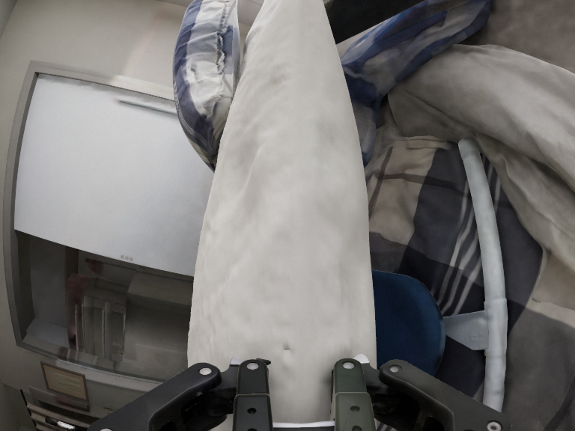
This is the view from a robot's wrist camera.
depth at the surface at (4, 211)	108.6 cm
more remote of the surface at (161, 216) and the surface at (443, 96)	the surface at (161, 216)
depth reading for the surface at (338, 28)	29.1 cm
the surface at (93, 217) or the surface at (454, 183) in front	the surface at (454, 183)
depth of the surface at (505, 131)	17.7 cm
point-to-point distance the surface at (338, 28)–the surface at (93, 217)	160.5 cm
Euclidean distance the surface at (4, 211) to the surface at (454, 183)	205.9 cm
